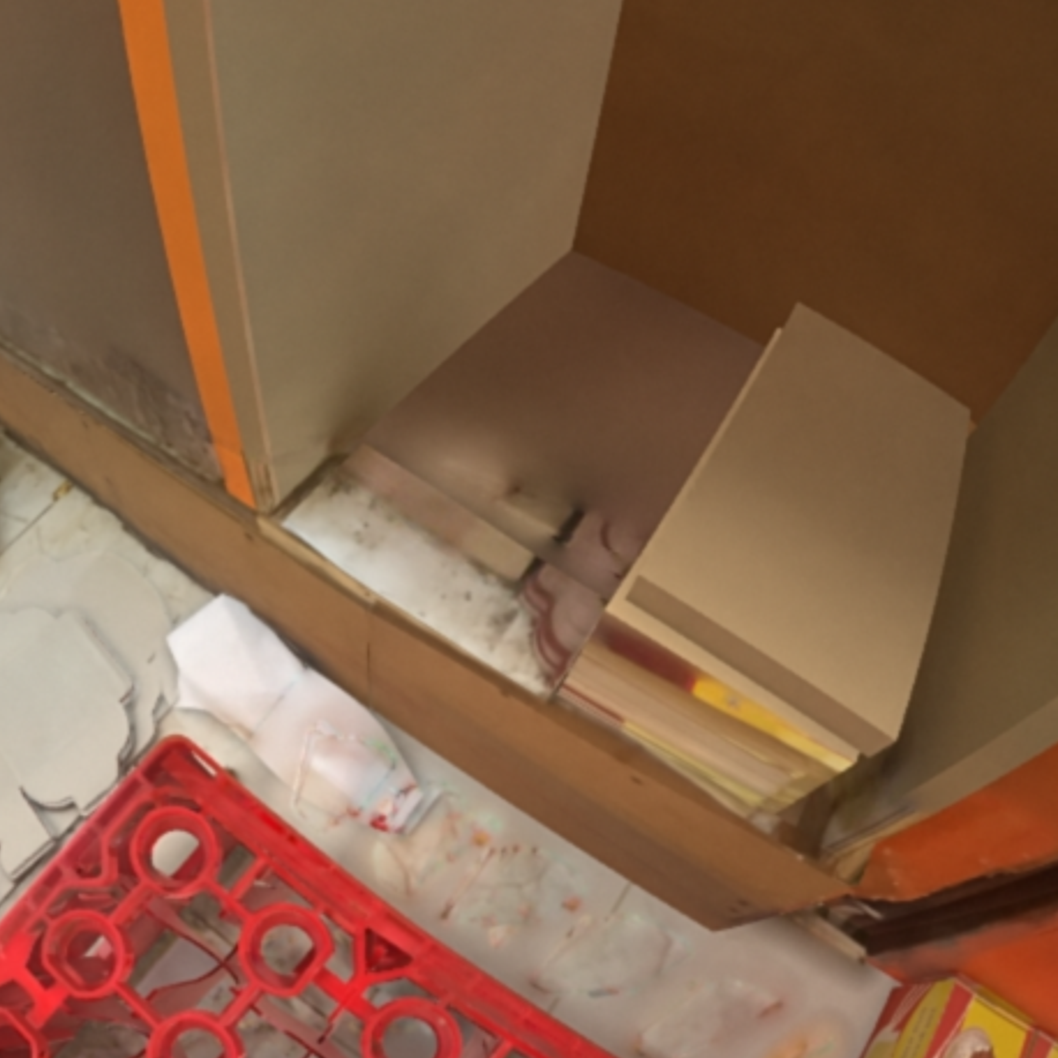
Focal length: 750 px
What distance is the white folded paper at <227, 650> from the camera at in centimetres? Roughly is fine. ~57 centimetres.
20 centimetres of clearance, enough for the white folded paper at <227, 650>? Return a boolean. True
